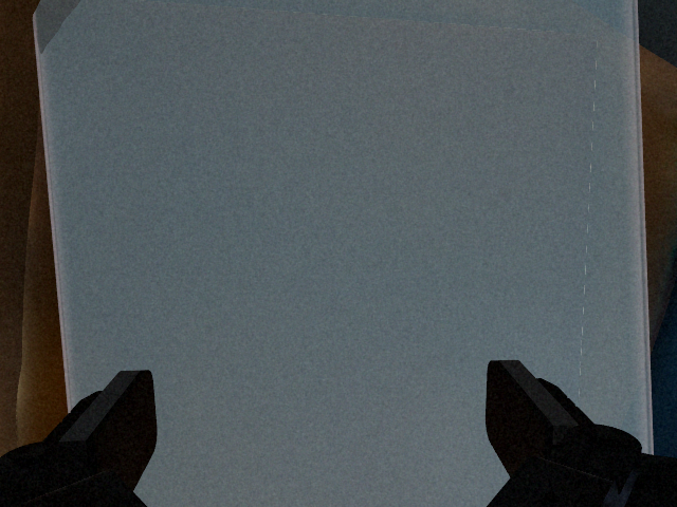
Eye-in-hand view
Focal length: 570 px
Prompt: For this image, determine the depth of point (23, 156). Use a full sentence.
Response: From the viewpoint of this photo, point (23, 156) is 16.2 centimeters away.

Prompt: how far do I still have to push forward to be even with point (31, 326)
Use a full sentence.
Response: Measured along the approach axis, the fingertips are short of point (31, 326) by 2.0 centimeters.

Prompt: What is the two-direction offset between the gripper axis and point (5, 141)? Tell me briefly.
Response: Shift 8.8 centimeters left and 6.6 centimeters up.

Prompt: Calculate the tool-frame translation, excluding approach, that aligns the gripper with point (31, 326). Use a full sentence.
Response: To aim the arm at point (31, 326), jog it 8.5 centimeters left and 1.2 centimeters up.

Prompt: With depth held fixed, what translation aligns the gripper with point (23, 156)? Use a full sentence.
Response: The gripper is lined up with point (23, 156) once it moves 8.4 centimeters left and 6.1 centimeters up.

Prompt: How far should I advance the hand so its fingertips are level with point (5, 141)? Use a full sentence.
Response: Depth-wise, along the approach, point (5, 141) lies in front of the fingers by 2.4 centimeters.

